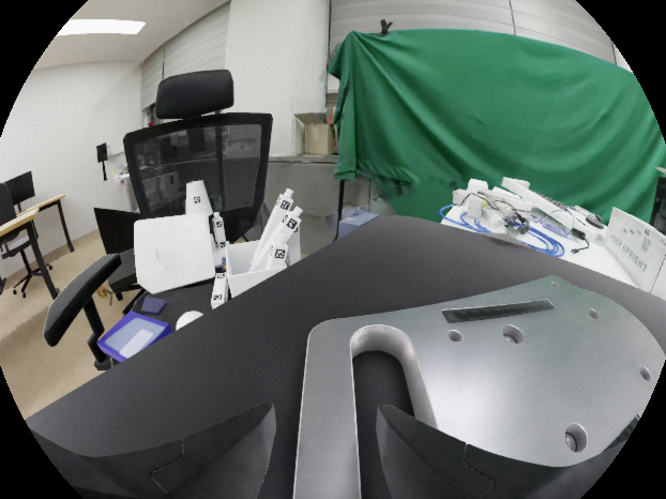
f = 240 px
Q: Depth estimate for the blue cable coil at (551, 241), please. [centimeters]
A: around 34.6 centimetres
Q: Let me know the depth of the point at (327, 263). [centimeters]
A: around 21.6 centimetres
Q: What's the z-distance of the point at (580, 184) from the camera? [centimeters]
A: around 64.3 centimetres
Q: How far is the point at (466, 244) from me, looking through this camera? [centimeters]
A: around 26.4 centimetres
Q: Quick sanity check: the point at (176, 267) more than 100 centimetres out from the camera?
A: no
Q: camera to the point at (559, 377) distance pls
[centimeters]
A: around 6.9 centimetres
Q: Give me the direct distance from the blue cable coil at (551, 241) to the point at (580, 184). [centimeters]
A: around 78.0 centimetres
